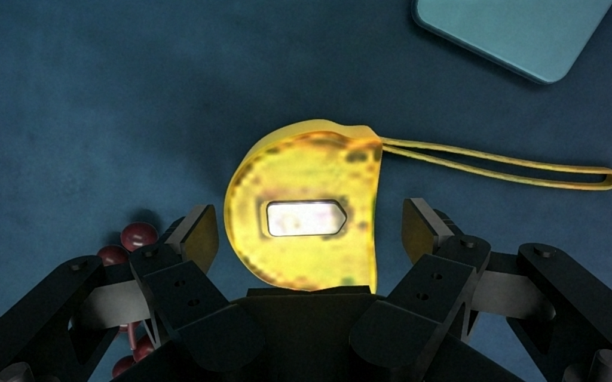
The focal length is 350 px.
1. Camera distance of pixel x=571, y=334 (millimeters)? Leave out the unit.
78
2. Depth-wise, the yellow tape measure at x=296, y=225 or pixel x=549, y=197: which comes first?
yellow tape measure at x=296, y=225
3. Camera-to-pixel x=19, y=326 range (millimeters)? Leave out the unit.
77
